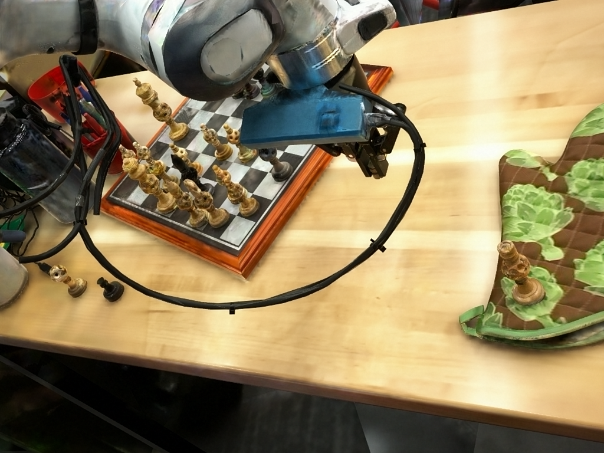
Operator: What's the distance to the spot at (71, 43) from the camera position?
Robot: 0.602 m
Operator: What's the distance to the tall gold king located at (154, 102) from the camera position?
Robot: 1.043 m
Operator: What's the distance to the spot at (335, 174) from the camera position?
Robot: 0.905 m
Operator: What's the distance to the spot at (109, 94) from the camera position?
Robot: 1.350 m
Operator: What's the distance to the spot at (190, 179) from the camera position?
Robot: 0.935 m
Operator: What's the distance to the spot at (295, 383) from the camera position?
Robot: 0.746 m
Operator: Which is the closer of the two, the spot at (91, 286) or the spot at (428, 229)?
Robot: The spot at (428, 229)
